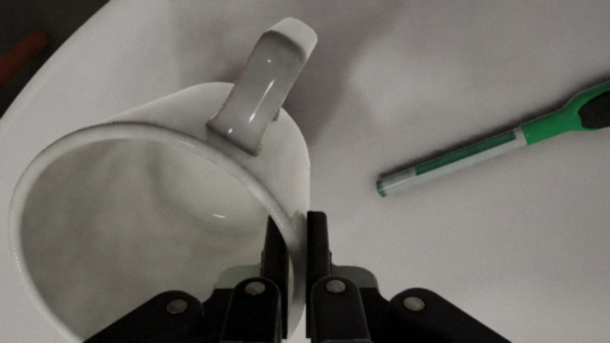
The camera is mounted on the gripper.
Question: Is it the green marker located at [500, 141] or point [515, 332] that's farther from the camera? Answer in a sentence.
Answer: Given the green marker located at [500, 141] and point [515, 332], the farther one from the lens is point [515, 332].

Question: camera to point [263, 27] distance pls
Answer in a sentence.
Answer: In camera coordinates, point [263, 27] has a depth of 23.5cm.

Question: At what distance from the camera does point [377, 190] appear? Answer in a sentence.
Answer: The z-distance from the camera to point [377, 190] is 25.5cm.

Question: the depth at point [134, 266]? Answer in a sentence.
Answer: The depth of point [134, 266] is 20.0cm.

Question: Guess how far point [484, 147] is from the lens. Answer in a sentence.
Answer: Point [484, 147] lies at roughly 23.9cm from the camera.

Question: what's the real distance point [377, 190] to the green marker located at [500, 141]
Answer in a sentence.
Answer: From point [377, 190] to the green marker located at [500, 141] it is 6.4cm.

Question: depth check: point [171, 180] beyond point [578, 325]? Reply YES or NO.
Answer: NO

